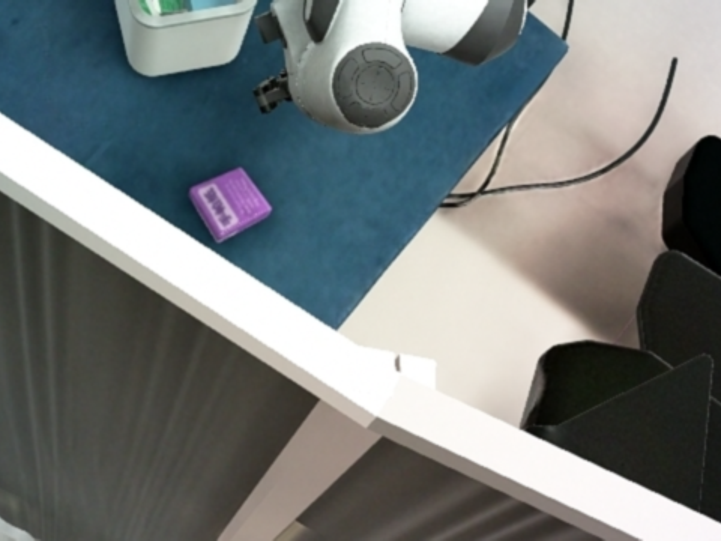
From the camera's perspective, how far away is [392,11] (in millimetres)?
1420

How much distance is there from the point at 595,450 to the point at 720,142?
0.862 meters

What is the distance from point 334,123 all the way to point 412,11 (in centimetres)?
11.4

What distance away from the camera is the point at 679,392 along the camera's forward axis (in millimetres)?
2058

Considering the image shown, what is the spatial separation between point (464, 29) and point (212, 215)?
0.537 metres

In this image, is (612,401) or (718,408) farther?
(718,408)

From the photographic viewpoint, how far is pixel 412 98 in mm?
1422

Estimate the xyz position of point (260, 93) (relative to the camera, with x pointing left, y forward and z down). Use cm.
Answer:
(9.5, 164.2, -16.8)

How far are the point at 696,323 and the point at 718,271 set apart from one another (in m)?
0.392

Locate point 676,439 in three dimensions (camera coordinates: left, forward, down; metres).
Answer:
(-0.371, 2.042, 0.198)

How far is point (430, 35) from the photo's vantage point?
146.0 centimetres

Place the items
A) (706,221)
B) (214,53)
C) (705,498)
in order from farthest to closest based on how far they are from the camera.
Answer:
1. (706,221)
2. (705,498)
3. (214,53)

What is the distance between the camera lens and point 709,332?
2.300 m

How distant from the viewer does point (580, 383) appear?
221.5cm

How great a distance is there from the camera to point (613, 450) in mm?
2026

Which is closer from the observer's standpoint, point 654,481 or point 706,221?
point 654,481

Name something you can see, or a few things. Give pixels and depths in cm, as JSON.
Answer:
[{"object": "white bin", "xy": [220, 33], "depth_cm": 187.4}, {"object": "purple box", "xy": [230, 205], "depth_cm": 191.5}]

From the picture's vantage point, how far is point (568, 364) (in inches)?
87.36
